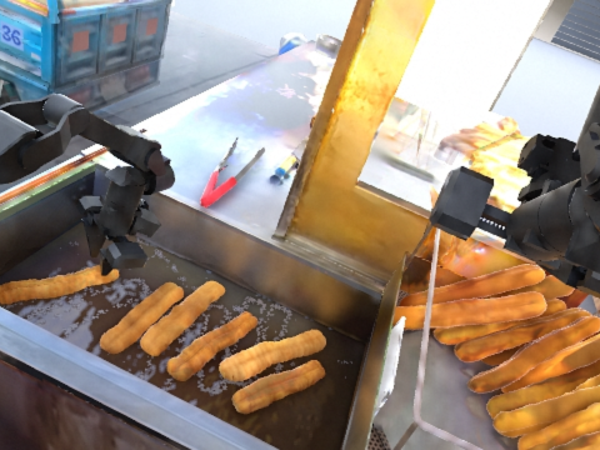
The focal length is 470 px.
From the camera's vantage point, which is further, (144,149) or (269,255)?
(269,255)

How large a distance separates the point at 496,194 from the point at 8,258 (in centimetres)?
119.3

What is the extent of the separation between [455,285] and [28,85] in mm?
2197

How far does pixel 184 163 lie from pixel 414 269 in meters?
0.560

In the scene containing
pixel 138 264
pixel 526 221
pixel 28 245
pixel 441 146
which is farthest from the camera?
pixel 441 146

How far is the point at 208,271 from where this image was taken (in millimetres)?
1019

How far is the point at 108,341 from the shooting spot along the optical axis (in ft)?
2.585

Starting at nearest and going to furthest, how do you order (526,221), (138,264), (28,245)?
(526,221)
(138,264)
(28,245)

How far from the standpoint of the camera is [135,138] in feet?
2.449

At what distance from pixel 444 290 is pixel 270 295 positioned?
14.09 inches

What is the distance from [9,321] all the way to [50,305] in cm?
22.3

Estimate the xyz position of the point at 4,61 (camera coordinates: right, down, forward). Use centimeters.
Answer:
(-134.9, -74.4, 215.8)

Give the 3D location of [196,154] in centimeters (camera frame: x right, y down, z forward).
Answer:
(-24.5, -16.8, 112.7)

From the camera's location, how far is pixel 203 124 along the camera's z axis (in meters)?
1.266

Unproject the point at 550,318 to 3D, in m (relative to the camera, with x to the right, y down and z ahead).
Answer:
(0.419, 0.156, 0.796)

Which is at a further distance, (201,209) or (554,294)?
(201,209)

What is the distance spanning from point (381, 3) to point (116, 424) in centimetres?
69.1

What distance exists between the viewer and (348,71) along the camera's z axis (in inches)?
30.63

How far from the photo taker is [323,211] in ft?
3.012

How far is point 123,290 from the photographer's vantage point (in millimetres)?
905

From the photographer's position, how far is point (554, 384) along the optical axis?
702 mm

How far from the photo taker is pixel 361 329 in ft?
3.181

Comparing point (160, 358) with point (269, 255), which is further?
point (269, 255)
